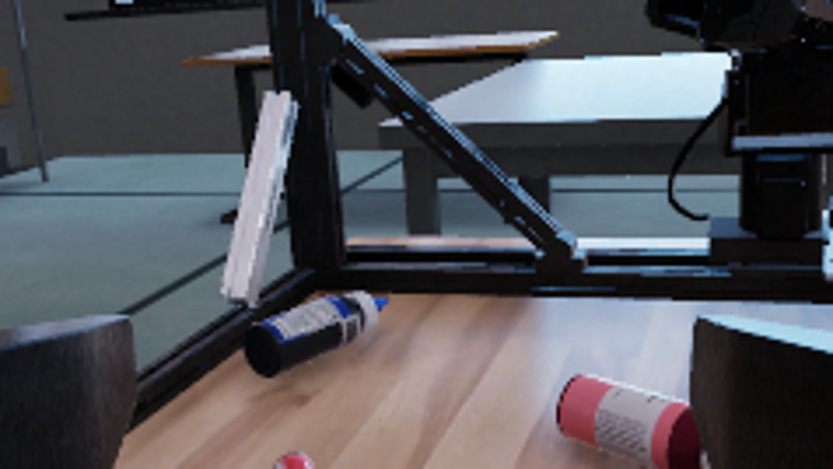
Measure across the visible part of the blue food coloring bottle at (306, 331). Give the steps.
Physical size ≈ 8.3 cm
Edge pixels: (245, 358), (359, 309)
Size in pixels = √((359 - 245)² + (358 - 309)²) = 124 px
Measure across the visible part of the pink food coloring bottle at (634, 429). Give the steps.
Physical size ≈ 3.3 cm
Edge pixels: (625, 458), (647, 392)
Size in pixels = √((647 - 625)² + (458 - 392)²) = 70 px
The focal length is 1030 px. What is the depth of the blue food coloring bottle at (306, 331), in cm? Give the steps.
Distance = focal length · physical size / size in pixels = 1030 · 8.3 / 124 = 68.9 cm
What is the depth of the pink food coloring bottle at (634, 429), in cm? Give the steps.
Distance = focal length · physical size / size in pixels = 1030 · 3.3 / 70 = 48.6 cm
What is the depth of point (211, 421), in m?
0.59
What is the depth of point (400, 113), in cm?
76.3
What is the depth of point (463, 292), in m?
0.79
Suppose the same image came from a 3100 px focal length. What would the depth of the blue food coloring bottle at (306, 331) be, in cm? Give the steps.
Distance = focal length · physical size / size in pixels = 3100 · 8.3 / 124 = 207.5 cm
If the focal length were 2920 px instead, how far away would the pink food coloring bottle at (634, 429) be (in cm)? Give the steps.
Distance = focal length · physical size / size in pixels = 2920 · 3.3 / 70 = 137.7 cm
